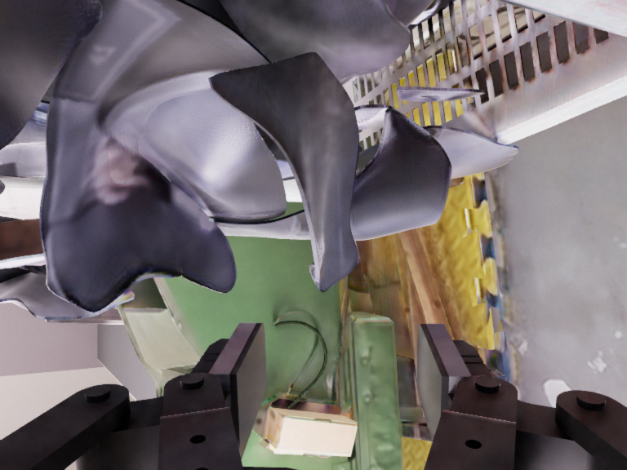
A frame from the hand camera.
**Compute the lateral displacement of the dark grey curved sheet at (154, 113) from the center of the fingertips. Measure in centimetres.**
Left 8.9 centimetres.

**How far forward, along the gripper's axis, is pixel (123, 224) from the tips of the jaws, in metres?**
0.118 metres.

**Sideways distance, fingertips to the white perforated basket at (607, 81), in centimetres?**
Right 15.1 centimetres.

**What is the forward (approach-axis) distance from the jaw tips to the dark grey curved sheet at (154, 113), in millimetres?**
108 millimetres.

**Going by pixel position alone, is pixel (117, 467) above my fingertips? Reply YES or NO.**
NO.

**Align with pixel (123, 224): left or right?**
Left.

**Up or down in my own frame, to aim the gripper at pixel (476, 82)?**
Up.

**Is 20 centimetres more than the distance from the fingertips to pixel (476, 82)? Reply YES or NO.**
NO.

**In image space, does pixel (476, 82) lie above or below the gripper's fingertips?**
Above.

